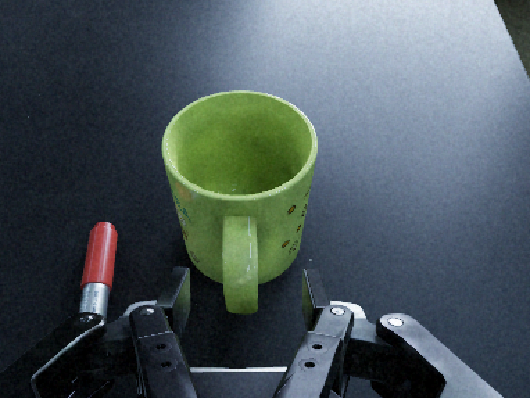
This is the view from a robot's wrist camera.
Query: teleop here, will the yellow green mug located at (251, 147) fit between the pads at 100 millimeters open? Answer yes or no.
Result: yes
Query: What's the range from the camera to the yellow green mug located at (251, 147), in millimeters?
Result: 290
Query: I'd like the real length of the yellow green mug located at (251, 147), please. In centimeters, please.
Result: 12.2
